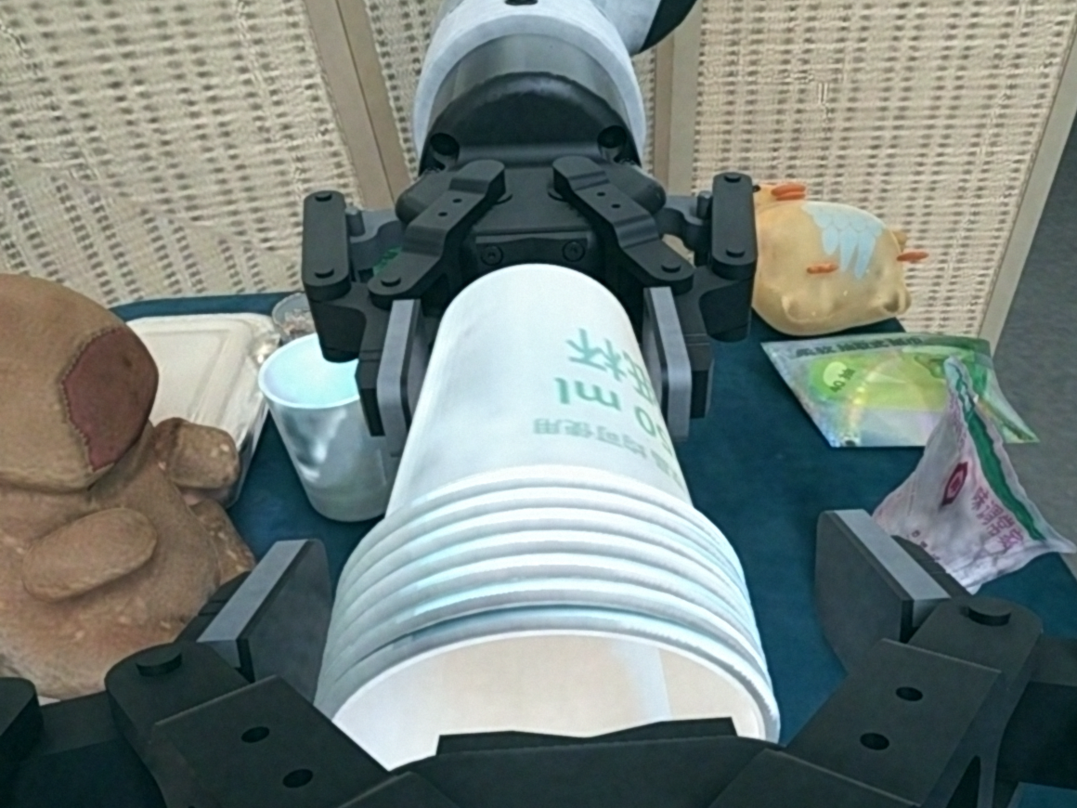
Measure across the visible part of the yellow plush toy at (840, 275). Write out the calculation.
Physical span ≈ 9.5 cm
Opposite edges: (840, 330), (841, 204)
Span in pixels = sqrt((841 - 840)^2 + (330 - 204)^2) = 126 px
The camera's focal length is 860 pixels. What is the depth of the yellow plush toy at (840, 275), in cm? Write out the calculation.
Depth = focal length * physical span / span in pixels = 860 * 9.5 / 126 = 64.8 cm
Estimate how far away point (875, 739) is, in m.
0.076
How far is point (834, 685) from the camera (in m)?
0.450
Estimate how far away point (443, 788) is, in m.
0.081
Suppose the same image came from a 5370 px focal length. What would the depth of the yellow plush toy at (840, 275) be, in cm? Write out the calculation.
Depth = focal length * physical span / span in pixels = 5370 * 9.5 / 126 = 404.9 cm
